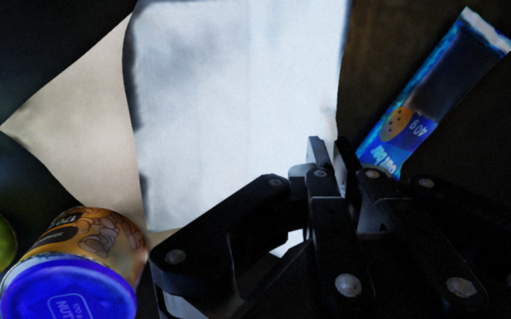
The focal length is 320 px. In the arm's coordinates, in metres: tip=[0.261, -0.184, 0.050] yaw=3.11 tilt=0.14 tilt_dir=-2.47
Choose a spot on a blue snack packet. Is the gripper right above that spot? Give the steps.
Blue snack packet: pixel (414, 105)
Where the gripper would land: (292, 113)
Offset right in the image ≈ 0.091 m
Offset up in the image ≈ 0.007 m
Image right, in the arm's axes = (cos(yaw), sin(yaw)) = (cos(3.11), sin(3.11)) = (-1.000, 0.032)
Image up, in the arm's axes = (-sin(yaw), cos(yaw)) = (-0.032, -1.000)
Move = offset right * image right + offset up * image up = 0.091 * (-1.000, 0.032) + 0.007 * (-0.032, -1.000) = (-0.091, -0.004) m
Target = tip + move = (0.261, -0.184) + (-0.091, -0.004) = (0.170, -0.188) m
Length of the move = sqrt((-0.091)^2 + (-0.004)^2) = 0.091 m
Lined up (within 0.02 m)? 0.091 >= 0.02, so no
